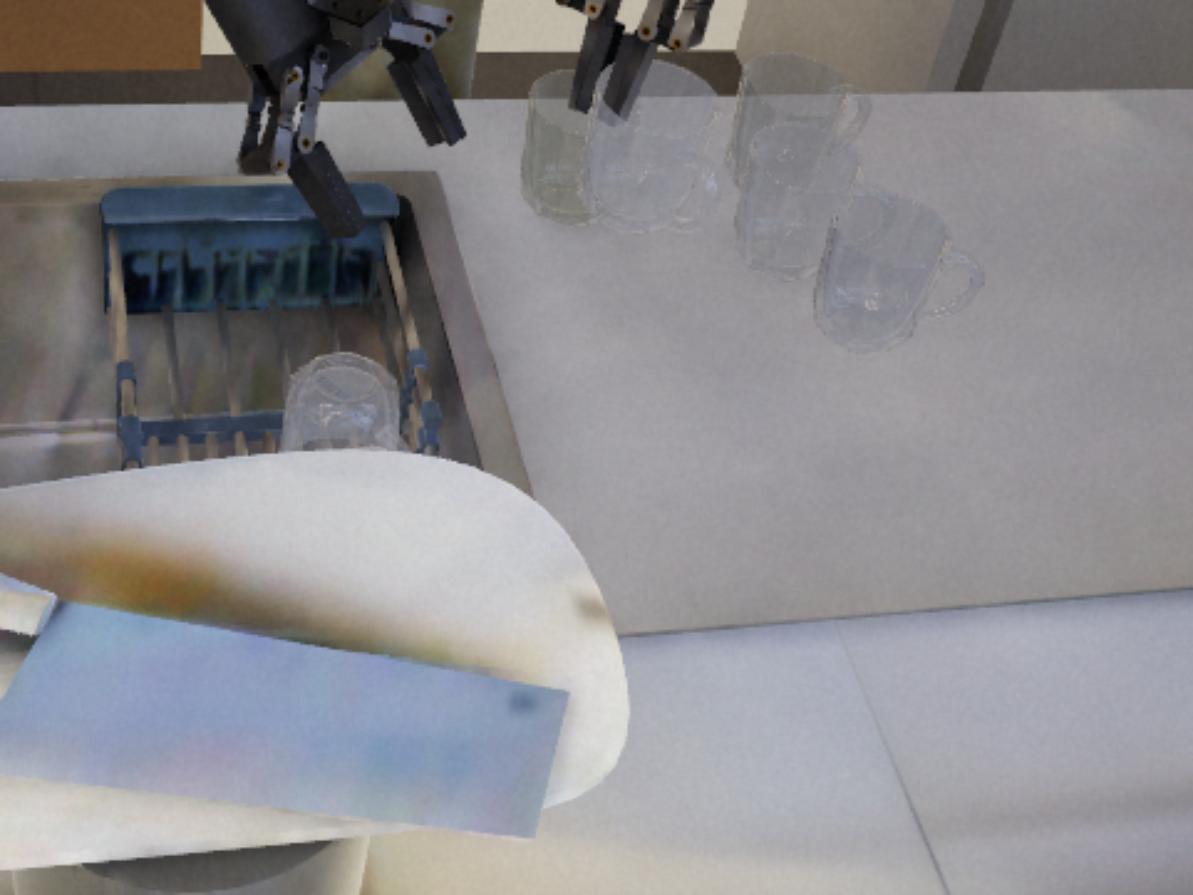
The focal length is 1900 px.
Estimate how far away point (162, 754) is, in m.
0.627
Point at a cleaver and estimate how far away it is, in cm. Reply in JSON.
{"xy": [408, 747], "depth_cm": 64.1}
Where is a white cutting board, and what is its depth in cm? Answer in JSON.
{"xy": [318, 526], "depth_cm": 71.1}
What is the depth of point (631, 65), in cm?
110.4
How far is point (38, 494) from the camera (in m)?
0.704
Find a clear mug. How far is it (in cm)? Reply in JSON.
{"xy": [641, 169], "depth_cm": 110.5}
